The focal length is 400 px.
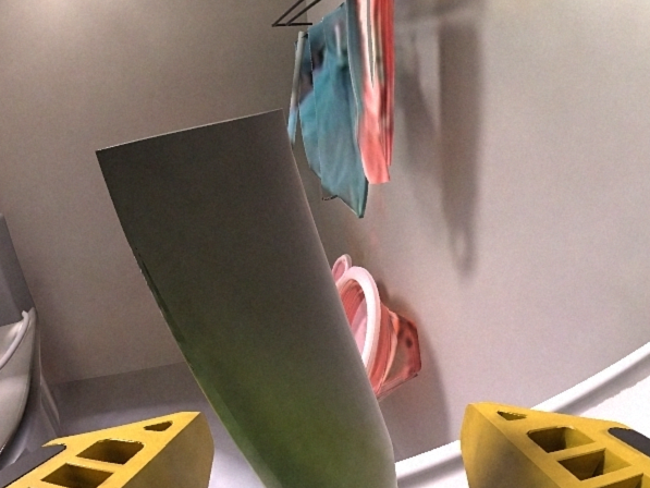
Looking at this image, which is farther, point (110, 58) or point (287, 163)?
point (110, 58)

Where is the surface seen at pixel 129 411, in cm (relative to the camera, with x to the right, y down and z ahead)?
(-69.2, 57.8, 120.7)

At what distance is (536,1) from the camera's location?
14.27 inches

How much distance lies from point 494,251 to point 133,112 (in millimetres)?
1107

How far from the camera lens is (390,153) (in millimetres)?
568

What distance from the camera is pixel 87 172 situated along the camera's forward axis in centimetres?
113.3

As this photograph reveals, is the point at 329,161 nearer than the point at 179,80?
Yes

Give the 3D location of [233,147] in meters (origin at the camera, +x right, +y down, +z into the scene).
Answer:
(-0.012, -0.012, 0.049)

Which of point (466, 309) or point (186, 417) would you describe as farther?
point (466, 309)

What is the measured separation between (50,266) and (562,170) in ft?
4.827

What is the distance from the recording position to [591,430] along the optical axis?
0.059 meters

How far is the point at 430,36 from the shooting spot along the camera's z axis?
23.06 inches

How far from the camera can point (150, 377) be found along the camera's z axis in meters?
1.383

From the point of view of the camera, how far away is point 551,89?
1.258 ft

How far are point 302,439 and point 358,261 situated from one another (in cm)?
108.5

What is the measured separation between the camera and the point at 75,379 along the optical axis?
1350 millimetres

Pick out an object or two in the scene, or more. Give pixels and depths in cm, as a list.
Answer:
- green tube (265, 268): 4.9 cm
- towel (370, 119): 53.4 cm

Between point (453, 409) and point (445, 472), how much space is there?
24.84 inches
